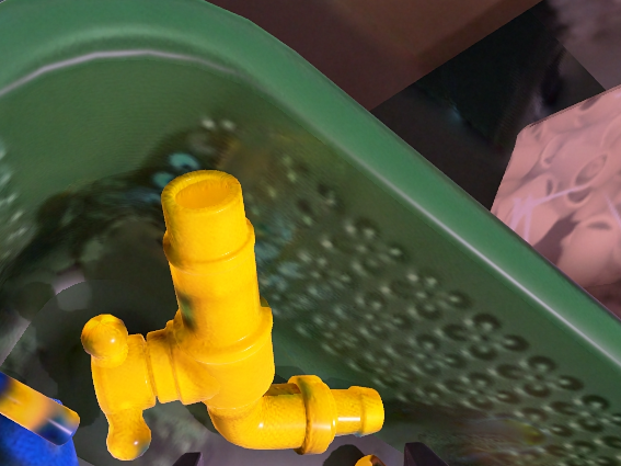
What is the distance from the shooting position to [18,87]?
11.7 centimetres

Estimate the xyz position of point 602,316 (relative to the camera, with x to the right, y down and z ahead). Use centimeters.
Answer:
(7.6, 2.2, 17.4)

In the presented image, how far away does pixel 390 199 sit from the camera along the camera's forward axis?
0.152m

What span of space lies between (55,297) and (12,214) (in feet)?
0.155

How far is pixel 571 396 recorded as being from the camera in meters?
0.192

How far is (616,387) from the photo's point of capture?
0.182 meters

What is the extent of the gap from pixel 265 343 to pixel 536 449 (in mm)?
107

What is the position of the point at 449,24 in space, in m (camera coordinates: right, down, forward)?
(0.069, -0.103, 0.329)

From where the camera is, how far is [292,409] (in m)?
0.205

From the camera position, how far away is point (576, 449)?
0.215m

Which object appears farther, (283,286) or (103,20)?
(283,286)

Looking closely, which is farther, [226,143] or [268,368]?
[268,368]

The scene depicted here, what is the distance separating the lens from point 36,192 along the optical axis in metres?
0.155

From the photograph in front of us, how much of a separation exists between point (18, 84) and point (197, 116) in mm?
41

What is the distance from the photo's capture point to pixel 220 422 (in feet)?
0.642

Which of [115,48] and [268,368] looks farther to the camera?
[268,368]

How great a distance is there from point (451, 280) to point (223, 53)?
0.079 meters
